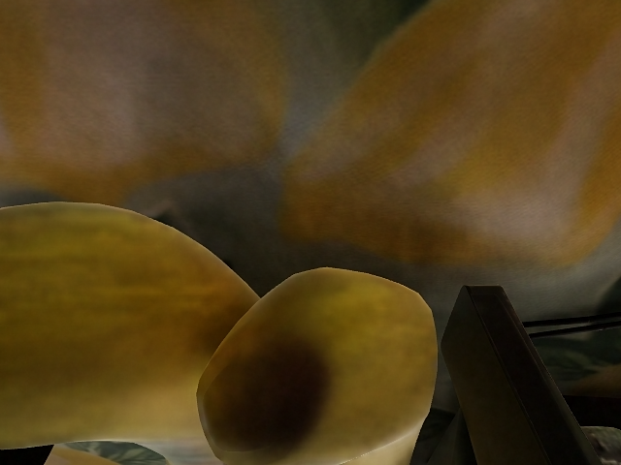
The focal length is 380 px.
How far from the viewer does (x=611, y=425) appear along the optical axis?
0.112 m

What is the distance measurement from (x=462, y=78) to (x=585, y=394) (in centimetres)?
11.9

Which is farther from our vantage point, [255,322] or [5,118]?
[5,118]

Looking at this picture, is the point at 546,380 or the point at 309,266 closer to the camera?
the point at 546,380

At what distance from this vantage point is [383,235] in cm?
8.3

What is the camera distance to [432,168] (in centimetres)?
7.0

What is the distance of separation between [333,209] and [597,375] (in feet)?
0.343

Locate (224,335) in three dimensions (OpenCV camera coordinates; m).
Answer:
(-0.012, 0.015, 0.055)

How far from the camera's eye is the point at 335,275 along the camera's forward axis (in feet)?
0.172

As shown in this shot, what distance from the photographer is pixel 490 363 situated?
63 mm

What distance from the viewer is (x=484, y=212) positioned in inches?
2.95

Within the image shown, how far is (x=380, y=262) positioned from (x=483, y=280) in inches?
0.97

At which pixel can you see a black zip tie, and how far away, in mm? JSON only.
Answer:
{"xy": [527, 325], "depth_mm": 103}

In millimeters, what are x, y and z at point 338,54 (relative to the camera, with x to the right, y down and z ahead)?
(4, -29, 61)

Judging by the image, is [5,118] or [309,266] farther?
[309,266]

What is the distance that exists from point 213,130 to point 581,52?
0.213ft

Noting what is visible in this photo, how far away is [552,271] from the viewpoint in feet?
0.283

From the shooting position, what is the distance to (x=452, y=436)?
0.126 m
